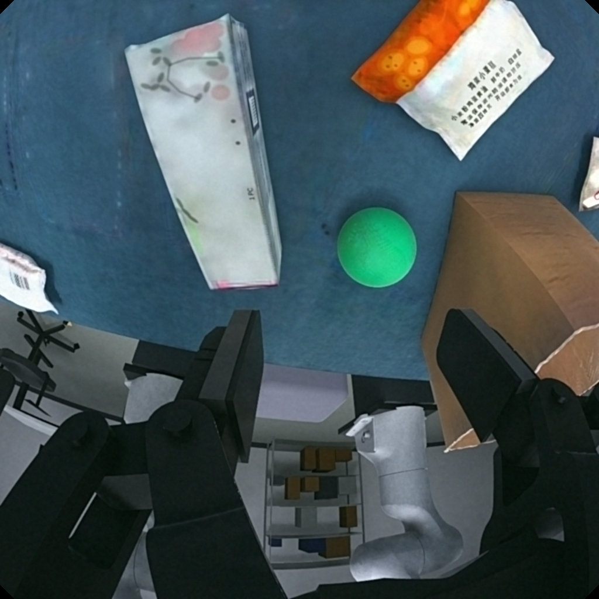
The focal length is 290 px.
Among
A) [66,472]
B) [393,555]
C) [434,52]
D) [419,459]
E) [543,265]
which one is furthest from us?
[419,459]

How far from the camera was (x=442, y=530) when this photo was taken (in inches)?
15.16

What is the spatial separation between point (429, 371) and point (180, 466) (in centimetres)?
35.8

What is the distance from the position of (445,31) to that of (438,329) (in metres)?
0.281

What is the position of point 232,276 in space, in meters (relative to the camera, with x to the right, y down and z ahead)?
(-0.053, -0.018, 0.221)

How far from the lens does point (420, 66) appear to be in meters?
0.118

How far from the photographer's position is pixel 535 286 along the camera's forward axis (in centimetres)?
12.6

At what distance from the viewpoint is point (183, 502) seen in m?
0.028

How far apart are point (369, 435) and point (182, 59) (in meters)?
0.675

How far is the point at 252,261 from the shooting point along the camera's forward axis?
0.686 ft

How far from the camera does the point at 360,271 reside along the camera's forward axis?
200mm

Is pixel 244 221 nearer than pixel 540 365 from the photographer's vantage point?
No

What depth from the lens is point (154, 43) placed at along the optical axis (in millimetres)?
92

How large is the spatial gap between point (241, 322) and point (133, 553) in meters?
0.469

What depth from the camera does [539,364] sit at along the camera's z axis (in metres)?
0.118

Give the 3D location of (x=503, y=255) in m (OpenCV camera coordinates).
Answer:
(0.135, -0.029, 0.154)

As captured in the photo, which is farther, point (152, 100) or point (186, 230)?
point (186, 230)
